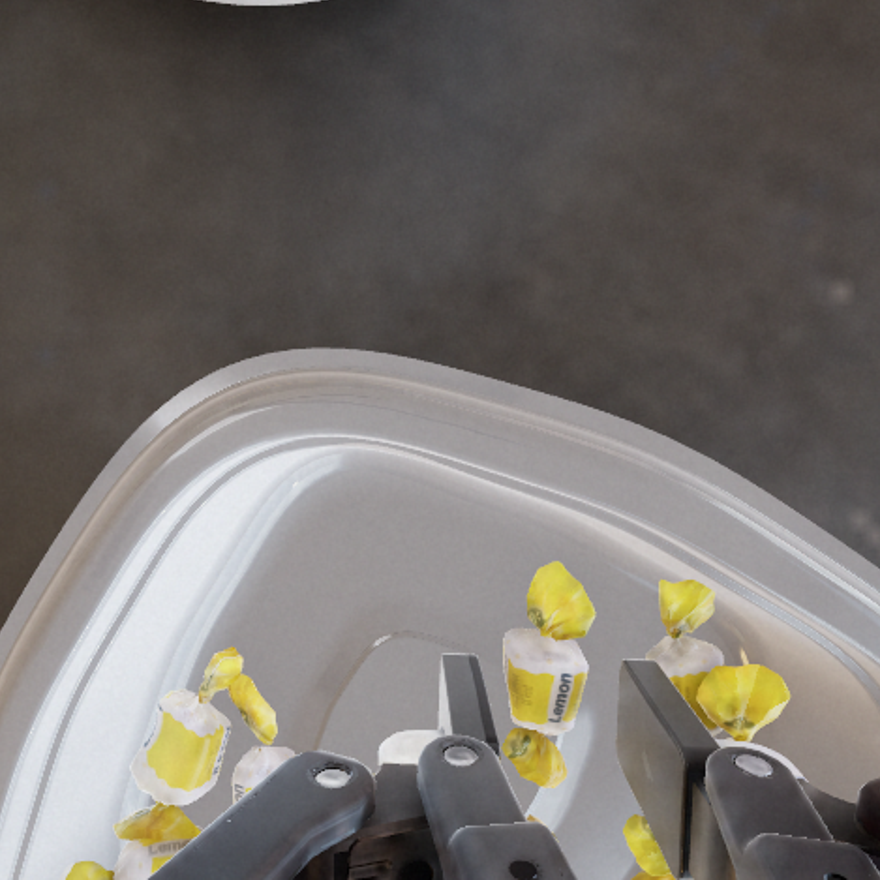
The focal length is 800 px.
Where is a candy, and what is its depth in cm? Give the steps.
Location: (186, 775)
Edges: (148, 735), (222, 756)
Span in the image = sqrt((222 - 148)^2 + (756 - 735)^2) = 77 px
True span: about 1.8 cm
Depth = focal length * true span / span in the image = 800 * 1.8 / 77 = 18.7 cm
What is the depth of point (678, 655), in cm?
17.7
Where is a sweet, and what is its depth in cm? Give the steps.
Location: (560, 670)
Edges: (529, 780), (557, 561)
Span in the image = sqrt((557 - 529)^2 + (780 - 561)^2) = 221 px
True span: about 5.1 cm
Depth = focal length * true span / span in the image = 800 * 5.1 / 221 = 18.5 cm
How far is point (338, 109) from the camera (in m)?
0.175
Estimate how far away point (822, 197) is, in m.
0.174
